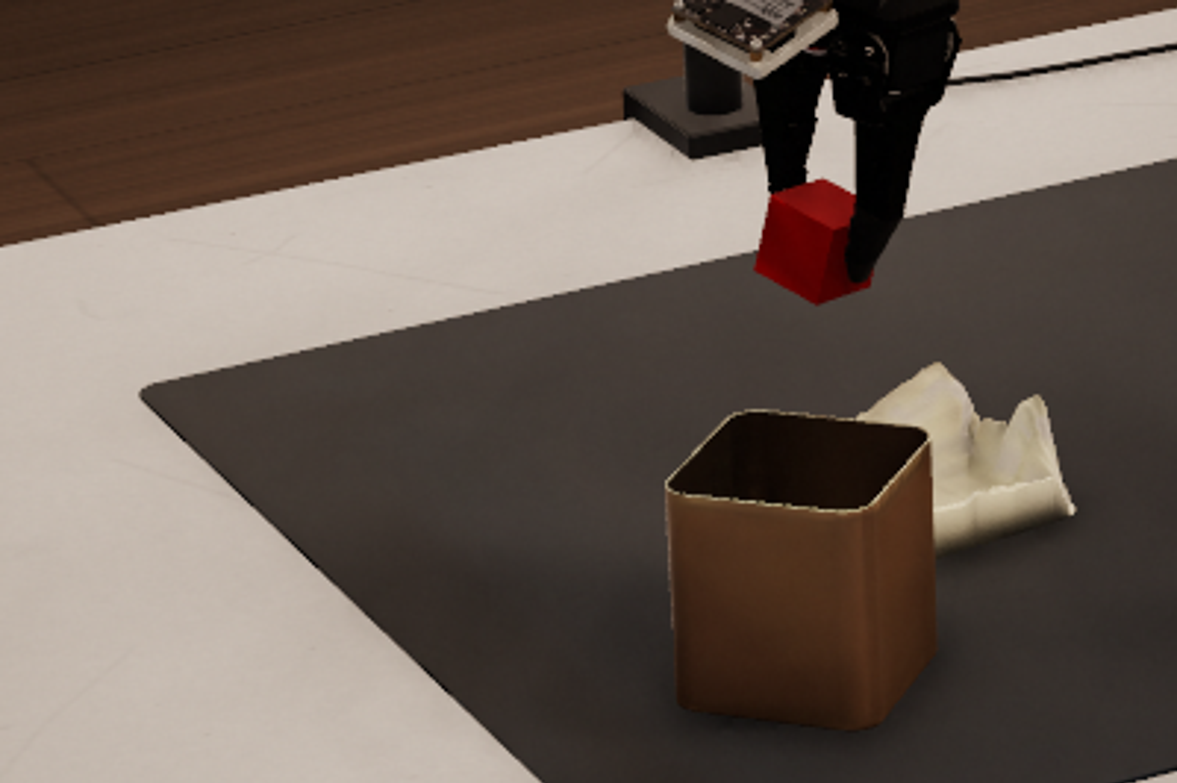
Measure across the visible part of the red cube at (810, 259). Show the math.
Physical span ≈ 4.2 cm
Edges: (794, 188), (821, 303)
Apparent span = √((821 − 794)² + (303 − 188)²) = 118 px
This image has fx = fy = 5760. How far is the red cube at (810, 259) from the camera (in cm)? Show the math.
Distance from the camera = focal length × physical span ÷ apparent span = 5760 × 4.2 ÷ 118 = 205.0 cm
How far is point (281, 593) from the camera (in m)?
2.054
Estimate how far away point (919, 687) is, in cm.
195.8
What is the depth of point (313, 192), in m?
2.419
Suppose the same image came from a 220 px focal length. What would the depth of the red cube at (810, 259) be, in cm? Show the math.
Distance from the camera = focal length × physical span ÷ apparent span = 220 × 4.2 ÷ 118 = 7.8 cm
